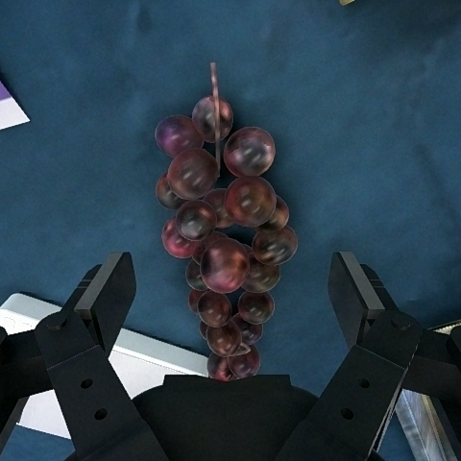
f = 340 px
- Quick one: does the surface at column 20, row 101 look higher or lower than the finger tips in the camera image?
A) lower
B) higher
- B
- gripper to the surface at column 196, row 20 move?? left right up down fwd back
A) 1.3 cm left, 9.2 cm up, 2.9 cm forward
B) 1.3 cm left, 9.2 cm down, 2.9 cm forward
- A
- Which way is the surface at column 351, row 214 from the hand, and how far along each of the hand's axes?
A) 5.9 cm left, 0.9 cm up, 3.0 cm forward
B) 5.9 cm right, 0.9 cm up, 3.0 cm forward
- B
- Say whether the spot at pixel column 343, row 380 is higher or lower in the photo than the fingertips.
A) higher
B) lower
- B
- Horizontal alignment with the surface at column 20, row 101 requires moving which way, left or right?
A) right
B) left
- B
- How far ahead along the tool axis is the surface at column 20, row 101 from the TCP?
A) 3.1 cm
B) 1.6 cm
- A
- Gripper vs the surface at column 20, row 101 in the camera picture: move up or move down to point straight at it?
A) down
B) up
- B
